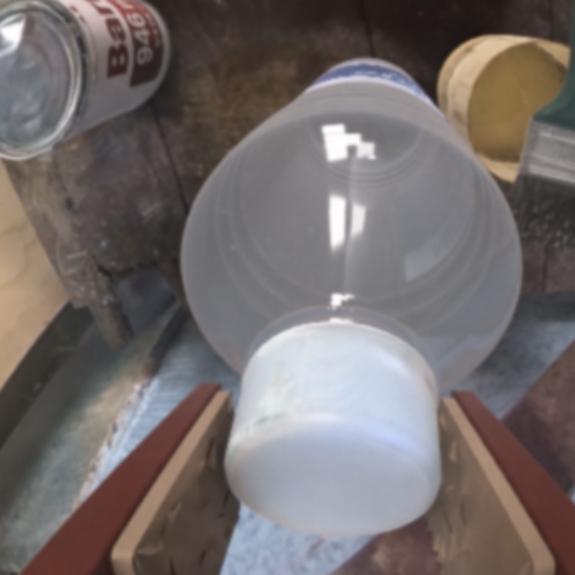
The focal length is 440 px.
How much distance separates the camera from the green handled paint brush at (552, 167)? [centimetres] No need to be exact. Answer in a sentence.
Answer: The z-distance from the camera to the green handled paint brush at (552, 167) is 22 cm.
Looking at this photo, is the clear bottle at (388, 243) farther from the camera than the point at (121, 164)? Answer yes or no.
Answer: no
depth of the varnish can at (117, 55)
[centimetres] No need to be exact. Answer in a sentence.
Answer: From where the picture was taken, the varnish can at (117, 55) is about 25 cm away.
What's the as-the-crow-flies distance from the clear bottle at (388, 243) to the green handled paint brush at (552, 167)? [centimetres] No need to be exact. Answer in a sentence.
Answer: As the crow flies, the clear bottle at (388, 243) to the green handled paint brush at (552, 167) is 21 cm.
